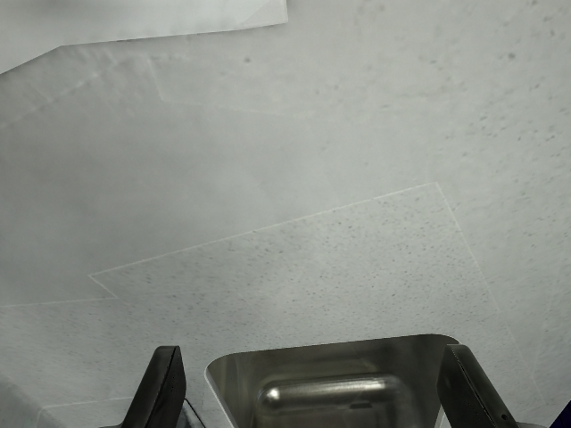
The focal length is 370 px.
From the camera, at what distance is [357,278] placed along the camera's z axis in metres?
0.296

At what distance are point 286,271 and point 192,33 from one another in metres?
0.178

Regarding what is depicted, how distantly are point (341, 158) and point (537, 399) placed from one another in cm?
43.1

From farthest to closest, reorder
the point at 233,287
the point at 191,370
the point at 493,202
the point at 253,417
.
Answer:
the point at 253,417 > the point at 191,370 > the point at 233,287 > the point at 493,202

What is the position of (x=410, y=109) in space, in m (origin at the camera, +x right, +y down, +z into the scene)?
(0.070, -0.059, 0.207)

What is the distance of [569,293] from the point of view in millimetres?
316

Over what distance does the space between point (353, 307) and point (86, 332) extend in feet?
0.786

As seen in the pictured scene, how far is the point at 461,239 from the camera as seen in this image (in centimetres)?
27.1

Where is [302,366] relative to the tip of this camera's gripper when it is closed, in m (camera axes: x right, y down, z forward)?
(0.023, 0.233, 0.533)

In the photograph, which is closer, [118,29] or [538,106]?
[118,29]

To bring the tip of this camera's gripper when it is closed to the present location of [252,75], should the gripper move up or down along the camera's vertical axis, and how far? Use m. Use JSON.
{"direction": "up", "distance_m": 0.117}

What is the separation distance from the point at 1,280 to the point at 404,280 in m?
0.317

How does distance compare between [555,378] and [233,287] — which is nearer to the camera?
[233,287]

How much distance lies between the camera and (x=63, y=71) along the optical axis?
0.618ft

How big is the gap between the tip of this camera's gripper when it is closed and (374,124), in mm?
131

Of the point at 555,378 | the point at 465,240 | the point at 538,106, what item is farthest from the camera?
the point at 555,378

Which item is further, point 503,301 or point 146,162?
point 503,301

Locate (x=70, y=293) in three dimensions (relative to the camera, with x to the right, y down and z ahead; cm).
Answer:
(-17.4, 6.5, 29.8)

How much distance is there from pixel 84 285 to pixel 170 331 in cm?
8.5

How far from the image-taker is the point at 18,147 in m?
0.215

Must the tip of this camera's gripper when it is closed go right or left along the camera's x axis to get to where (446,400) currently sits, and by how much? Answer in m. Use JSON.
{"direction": "right", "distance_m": 0.043}

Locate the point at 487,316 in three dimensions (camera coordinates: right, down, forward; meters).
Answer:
(0.183, 0.092, 0.333)

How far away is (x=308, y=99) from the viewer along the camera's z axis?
7.92 inches

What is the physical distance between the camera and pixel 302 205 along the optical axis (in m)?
0.247

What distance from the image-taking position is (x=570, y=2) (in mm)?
175

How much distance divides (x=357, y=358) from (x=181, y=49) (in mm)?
607

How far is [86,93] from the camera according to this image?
0.642ft
